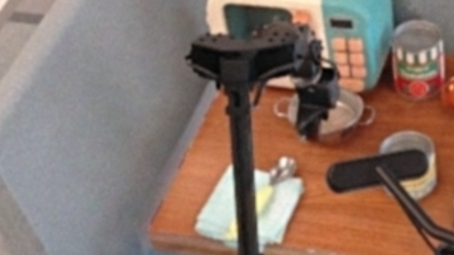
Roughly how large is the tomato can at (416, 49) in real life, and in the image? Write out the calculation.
Actual span ≈ 10.5 cm
Edge pixels: (415, 21), (420, 99)
Apparent span = sqrt((420 - 415)^2 + (99 - 21)^2) = 78 px
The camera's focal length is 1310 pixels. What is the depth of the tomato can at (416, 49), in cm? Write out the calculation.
Distance = focal length * actual span / apparent span = 1310 * 10.5 / 78 = 176.3 cm
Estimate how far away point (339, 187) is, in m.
1.13
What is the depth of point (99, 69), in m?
1.66
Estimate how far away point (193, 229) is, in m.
1.61
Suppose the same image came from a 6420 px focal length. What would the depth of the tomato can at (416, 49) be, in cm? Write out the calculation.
Distance = focal length * actual span / apparent span = 6420 * 10.5 / 78 = 864.2 cm
